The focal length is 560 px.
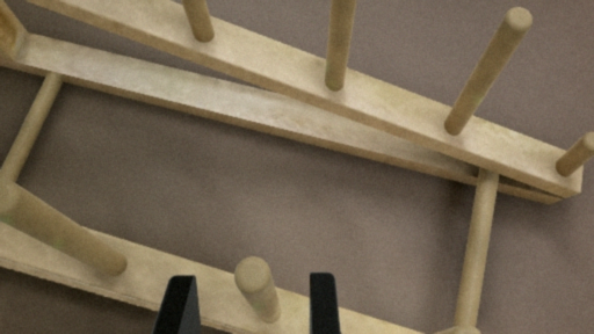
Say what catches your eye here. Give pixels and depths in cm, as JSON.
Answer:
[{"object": "wooden dish rack", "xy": [495, 161], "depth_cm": 24.0}]

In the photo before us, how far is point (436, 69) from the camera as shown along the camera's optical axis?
0.293m

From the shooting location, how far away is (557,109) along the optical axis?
285 millimetres

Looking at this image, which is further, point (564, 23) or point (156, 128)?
point (564, 23)

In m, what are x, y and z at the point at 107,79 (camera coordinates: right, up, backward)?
(-0.095, 0.044, -0.278)

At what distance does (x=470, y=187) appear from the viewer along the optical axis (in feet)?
0.886

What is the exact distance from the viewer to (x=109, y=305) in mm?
250

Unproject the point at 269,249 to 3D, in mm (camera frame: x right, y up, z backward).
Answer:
(-13, -39, -259)

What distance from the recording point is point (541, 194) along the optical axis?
25.8cm

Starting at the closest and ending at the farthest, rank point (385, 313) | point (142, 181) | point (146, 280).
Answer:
1. point (146, 280)
2. point (385, 313)
3. point (142, 181)

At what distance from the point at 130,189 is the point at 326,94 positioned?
109 millimetres

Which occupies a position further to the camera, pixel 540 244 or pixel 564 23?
pixel 564 23

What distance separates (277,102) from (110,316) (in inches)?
4.93

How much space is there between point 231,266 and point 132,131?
85 mm

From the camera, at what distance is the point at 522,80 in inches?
11.44

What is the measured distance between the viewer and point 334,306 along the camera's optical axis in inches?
5.06

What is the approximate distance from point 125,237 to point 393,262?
0.411 ft

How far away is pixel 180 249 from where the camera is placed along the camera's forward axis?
25.9cm
